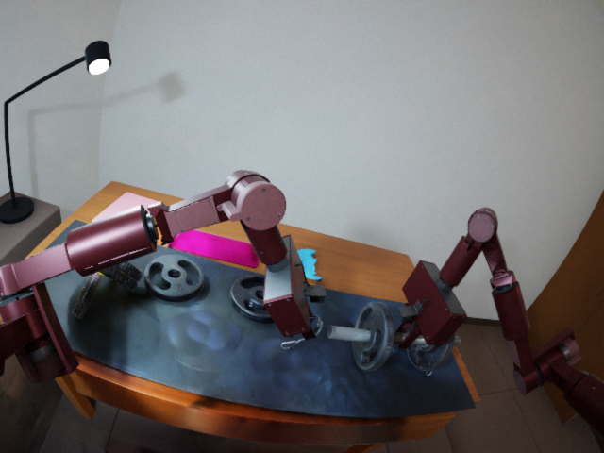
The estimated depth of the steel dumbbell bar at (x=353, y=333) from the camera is 22 inches.
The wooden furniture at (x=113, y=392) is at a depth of 15 inches.
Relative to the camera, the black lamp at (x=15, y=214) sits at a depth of 22 inches.
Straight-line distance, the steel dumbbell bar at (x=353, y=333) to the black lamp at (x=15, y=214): 39 inches.
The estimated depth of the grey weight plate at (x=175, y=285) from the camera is 23 inches.
